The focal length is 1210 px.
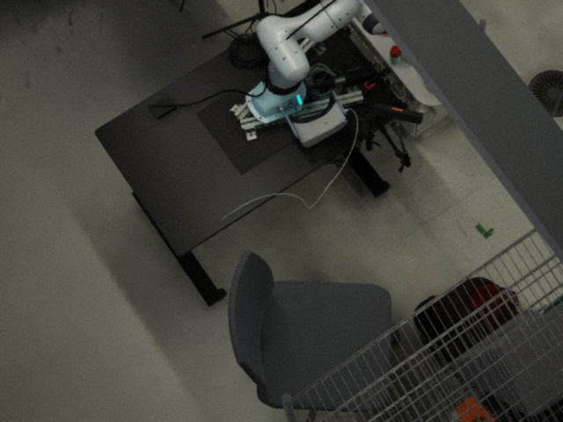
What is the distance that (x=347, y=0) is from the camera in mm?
4044

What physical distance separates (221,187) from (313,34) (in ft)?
2.24

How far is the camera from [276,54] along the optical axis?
4082 mm

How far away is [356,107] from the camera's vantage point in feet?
14.70

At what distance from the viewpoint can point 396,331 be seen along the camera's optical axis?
15.993 ft

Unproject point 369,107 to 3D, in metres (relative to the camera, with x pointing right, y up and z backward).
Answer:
(0.326, 0.381, -4.477)

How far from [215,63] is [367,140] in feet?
2.14

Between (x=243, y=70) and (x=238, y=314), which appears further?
(x=243, y=70)

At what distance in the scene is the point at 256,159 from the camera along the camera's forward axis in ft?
14.50

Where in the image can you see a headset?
[329, 124]

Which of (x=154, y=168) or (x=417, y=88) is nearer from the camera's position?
(x=154, y=168)

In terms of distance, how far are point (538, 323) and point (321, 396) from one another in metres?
0.88

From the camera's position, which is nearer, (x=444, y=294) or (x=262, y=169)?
(x=444, y=294)

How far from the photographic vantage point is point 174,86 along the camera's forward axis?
14.915 feet

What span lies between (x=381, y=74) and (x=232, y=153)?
2.038 ft

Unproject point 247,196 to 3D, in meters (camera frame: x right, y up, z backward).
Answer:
(-0.122, 0.052, -4.375)

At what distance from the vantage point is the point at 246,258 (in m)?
4.10

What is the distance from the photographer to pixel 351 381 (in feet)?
14.41
